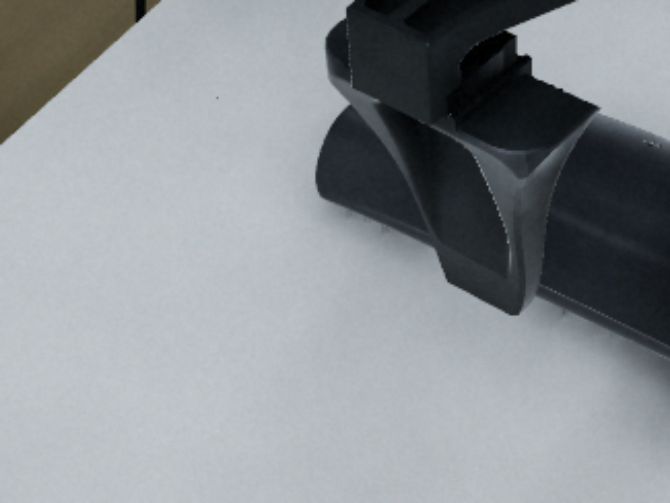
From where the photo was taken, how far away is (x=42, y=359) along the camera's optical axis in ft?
1.699

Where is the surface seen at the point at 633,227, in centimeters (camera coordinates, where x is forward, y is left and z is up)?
(50.3, -8.4, 0.7)

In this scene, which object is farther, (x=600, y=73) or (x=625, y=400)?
(x=600, y=73)

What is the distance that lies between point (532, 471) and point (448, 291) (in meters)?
0.068

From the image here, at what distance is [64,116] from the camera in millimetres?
584

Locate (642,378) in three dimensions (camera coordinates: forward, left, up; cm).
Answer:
(51.8, -8.8, -3.7)

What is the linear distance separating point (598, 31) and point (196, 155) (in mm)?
149

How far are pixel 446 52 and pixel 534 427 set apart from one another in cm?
19.9

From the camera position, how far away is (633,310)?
19.92 inches

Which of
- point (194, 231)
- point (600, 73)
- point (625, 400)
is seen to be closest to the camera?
point (625, 400)

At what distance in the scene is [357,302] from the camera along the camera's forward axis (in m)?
0.535

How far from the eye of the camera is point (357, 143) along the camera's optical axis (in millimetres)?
531

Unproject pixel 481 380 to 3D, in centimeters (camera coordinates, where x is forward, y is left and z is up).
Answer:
(51.6, -4.2, -3.7)

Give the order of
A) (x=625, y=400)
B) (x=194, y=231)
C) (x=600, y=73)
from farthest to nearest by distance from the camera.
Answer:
(x=600, y=73) → (x=194, y=231) → (x=625, y=400)

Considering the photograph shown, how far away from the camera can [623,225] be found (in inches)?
19.82

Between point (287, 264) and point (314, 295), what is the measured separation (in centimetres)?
1.5

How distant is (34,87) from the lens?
1.683 m

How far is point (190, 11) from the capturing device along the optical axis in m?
0.620

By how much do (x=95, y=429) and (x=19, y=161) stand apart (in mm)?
108

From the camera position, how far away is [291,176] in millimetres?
569

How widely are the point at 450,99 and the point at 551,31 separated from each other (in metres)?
0.286
